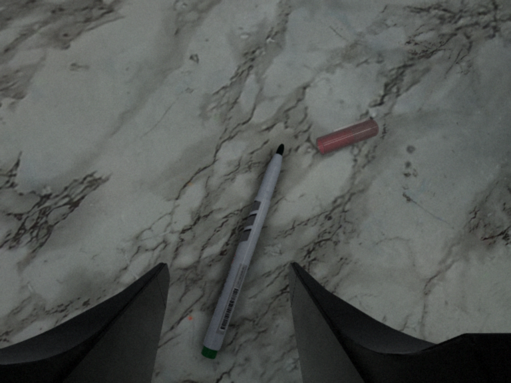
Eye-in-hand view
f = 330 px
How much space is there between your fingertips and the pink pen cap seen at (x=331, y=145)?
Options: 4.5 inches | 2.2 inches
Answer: 4.5 inches
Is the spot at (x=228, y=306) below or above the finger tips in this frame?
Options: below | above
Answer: below
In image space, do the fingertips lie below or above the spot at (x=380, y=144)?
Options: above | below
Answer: below
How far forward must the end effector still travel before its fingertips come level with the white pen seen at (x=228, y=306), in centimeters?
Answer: 1.0 centimeters.
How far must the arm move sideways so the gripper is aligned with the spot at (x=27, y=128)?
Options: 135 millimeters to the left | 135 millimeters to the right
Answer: 135 millimeters to the left
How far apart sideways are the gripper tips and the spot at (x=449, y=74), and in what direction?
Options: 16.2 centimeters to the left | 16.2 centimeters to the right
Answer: 16.2 centimeters to the right
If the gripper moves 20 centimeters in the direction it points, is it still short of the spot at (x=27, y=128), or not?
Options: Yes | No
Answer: No
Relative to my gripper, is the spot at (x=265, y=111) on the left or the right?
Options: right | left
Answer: right
